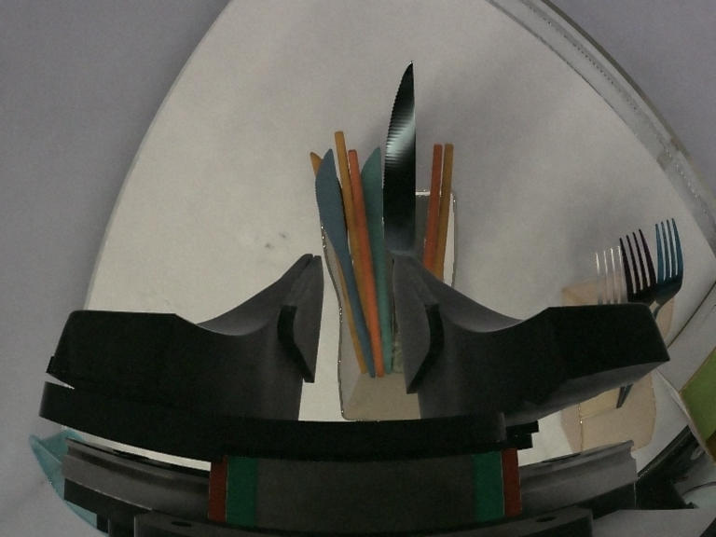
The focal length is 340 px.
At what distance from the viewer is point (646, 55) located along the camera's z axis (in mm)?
185

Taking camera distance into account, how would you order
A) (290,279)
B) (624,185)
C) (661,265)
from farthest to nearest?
(624,185) → (661,265) → (290,279)

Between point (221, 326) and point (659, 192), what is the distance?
1.114 ft

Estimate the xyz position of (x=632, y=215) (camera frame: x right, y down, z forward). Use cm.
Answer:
(23.6, -4.5, 22.3)

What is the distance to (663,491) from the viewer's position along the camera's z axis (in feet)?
0.807

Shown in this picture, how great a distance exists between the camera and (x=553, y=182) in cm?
23.0

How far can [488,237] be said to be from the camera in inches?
9.79

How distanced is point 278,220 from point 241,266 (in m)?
0.054

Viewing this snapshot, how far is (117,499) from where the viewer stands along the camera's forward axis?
29 mm

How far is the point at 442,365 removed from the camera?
0.291 ft

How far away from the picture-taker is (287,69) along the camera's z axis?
0.780 ft

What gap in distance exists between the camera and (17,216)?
18.4 cm

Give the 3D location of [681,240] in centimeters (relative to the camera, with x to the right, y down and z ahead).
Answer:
(30.7, -2.6, 21.7)

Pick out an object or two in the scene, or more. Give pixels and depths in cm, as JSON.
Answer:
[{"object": "blue fork", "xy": [667, 284], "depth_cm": 16.3}, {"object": "green knife", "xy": [376, 195], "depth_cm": 18.6}, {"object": "orange chopstick", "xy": [437, 159], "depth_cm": 16.7}, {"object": "serrated knife", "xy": [401, 158], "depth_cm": 17.3}]

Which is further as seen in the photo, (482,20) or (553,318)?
(482,20)

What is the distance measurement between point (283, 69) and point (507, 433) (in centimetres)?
27.9

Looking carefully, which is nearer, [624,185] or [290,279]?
[290,279]

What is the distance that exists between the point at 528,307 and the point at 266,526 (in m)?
0.277
